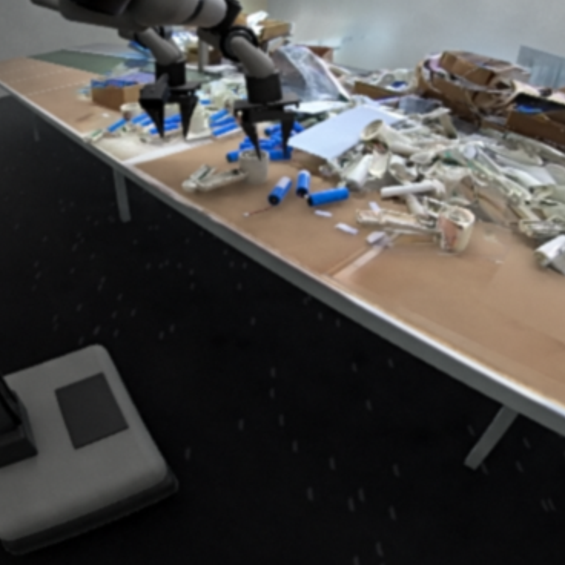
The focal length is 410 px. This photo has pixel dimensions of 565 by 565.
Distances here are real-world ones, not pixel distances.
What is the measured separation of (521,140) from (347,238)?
1.447ft

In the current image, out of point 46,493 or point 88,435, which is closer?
point 46,493

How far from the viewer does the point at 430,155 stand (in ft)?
2.191

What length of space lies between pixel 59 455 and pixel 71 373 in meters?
0.257

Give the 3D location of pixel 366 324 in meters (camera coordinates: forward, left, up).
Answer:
(0.513, -0.105, -0.055)

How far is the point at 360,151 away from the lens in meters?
0.773

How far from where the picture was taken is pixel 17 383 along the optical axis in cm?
96.8

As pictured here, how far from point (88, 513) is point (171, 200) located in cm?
75.5

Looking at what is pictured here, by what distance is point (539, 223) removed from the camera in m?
0.615

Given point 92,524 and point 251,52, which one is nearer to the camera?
point 251,52

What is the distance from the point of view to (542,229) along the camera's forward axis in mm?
590

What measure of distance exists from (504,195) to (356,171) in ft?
0.901

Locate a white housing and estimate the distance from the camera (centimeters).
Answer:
(455, 229), 56.3 centimeters

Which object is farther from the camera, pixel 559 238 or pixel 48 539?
pixel 48 539

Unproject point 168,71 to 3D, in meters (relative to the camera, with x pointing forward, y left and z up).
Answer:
(0.613, 0.199, 0.350)

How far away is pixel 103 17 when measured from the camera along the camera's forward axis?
0.990ft

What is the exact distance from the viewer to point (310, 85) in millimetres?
1164

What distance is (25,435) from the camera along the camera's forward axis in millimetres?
774
